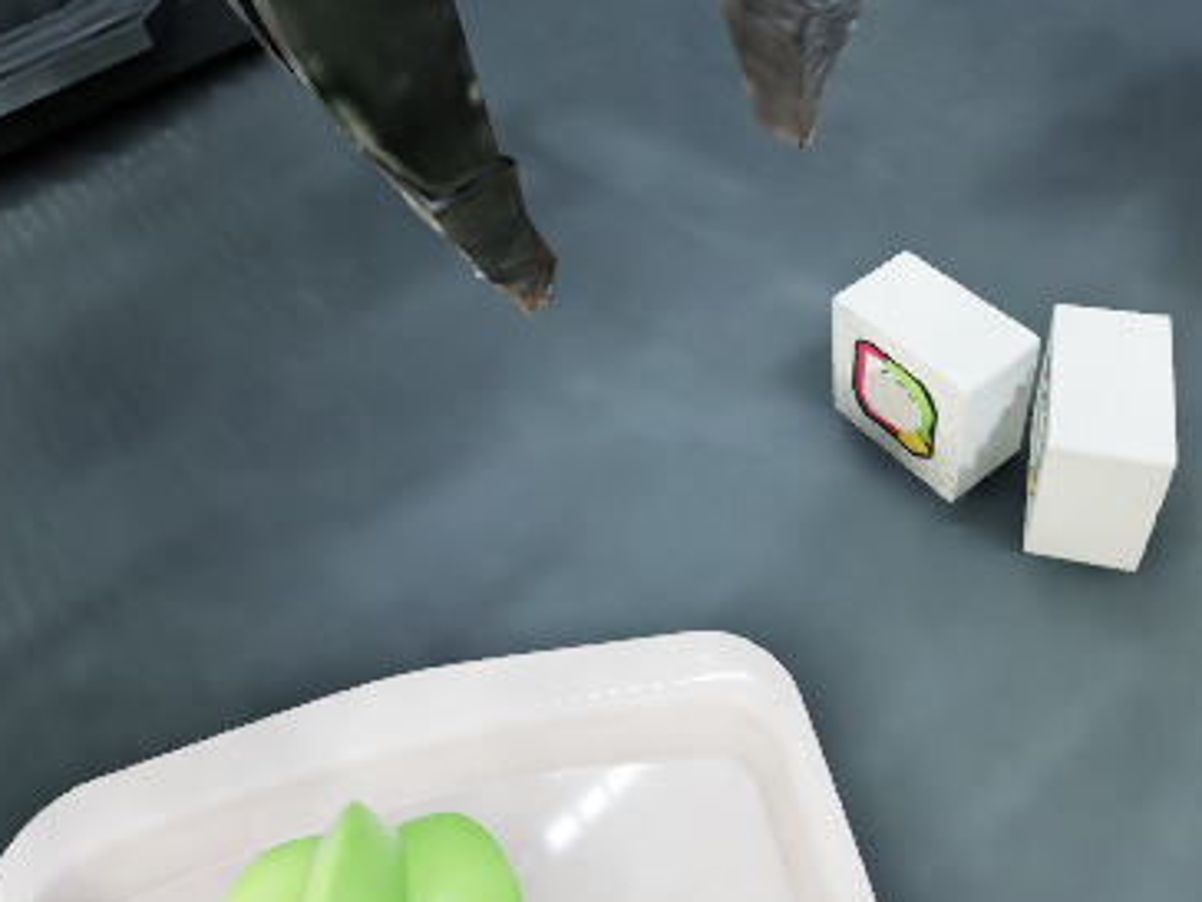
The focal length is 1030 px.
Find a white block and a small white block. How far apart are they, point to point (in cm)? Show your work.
White block: at (1101, 480), depth ≈ 19.0 cm
Small white block: at (979, 371), depth ≈ 20.1 cm
Difference in the image plane ≈ 2.7 cm
Depth difference = 20.1 - 19.0 = 1.1 cm
Total distance = √(difference in the image plane² + depth difference²) = √(2.7² + 1.1²) = 2.9 cm
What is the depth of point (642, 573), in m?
0.223
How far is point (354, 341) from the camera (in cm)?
28.7
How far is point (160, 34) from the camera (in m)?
0.364
